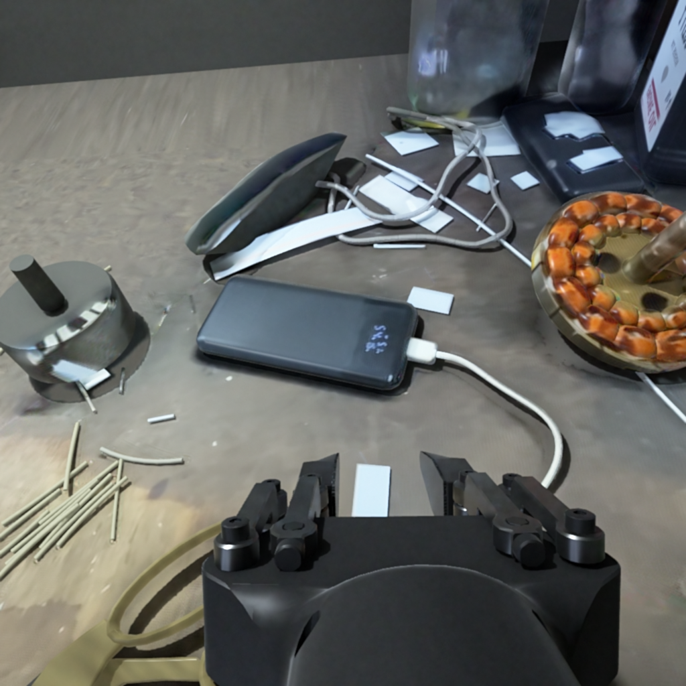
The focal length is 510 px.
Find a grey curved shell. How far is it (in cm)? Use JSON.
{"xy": [261, 203], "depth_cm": 38.2}
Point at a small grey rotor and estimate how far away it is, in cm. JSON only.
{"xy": [52, 308], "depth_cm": 32.3}
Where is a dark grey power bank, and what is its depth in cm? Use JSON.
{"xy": [311, 329], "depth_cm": 34.3}
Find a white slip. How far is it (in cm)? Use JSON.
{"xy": [369, 498], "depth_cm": 28.1}
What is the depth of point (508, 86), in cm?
46.4
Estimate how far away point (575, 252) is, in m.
0.326
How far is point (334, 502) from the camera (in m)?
0.171
